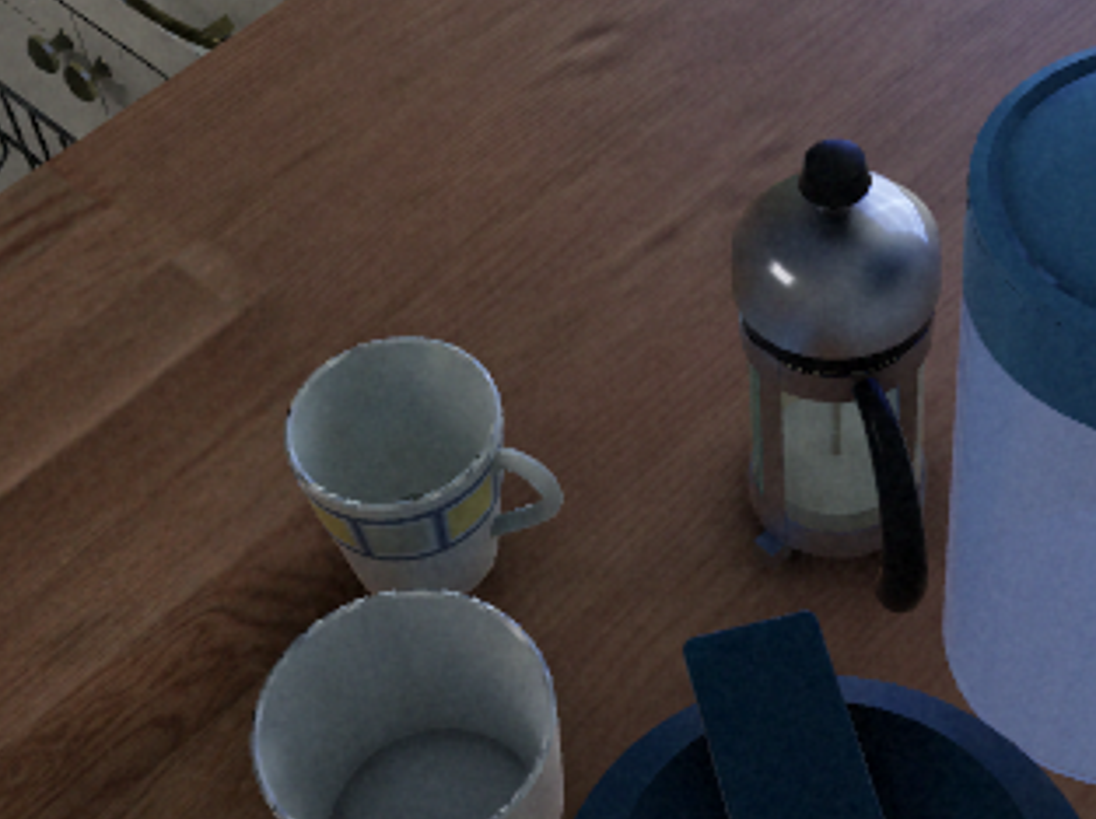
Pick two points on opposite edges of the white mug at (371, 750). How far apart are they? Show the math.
Physical size: about 10.6 cm
Edge pixels: (252, 711), (559, 813)
Size in pixels = sqrt((559 - 252)^2 + (813 - 711)^2) = 324 px
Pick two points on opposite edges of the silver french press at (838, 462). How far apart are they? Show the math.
Physical size: about 6.4 cm
Edge pixels: (750, 462), (924, 462)
Size in pixels = 924 - 750 = 174 px
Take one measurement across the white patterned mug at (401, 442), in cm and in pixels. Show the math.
Physical size: about 10.2 cm
Edge pixels: (343, 350), (486, 576)
Size in pixels = sqrt((486 - 343)^2 + (576 - 350)^2) = 267 px
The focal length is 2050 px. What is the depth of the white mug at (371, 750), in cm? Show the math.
Depth = focal length * physical size / size in pixels = 2050 * 10.6 / 324 = 67.1 cm
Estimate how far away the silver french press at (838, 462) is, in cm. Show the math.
Depth = focal length * physical size / size in pixels = 2050 * 6.4 / 174 = 75.4 cm
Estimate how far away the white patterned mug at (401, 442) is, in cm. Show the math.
Depth = focal length * physical size / size in pixels = 2050 * 10.2 / 267 = 78.3 cm
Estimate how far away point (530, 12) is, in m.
1.008
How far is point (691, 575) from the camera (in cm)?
78.0
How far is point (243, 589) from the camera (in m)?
0.797
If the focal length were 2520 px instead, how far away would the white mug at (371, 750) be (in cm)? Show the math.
Depth = focal length * physical size / size in pixels = 2520 * 10.6 / 324 = 82.4 cm
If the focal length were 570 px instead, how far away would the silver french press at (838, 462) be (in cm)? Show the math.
Depth = focal length * physical size / size in pixels = 570 * 6.4 / 174 = 21.0 cm
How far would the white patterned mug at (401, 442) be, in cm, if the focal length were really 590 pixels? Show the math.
Depth = focal length * physical size / size in pixels = 590 * 10.2 / 267 = 22.5 cm
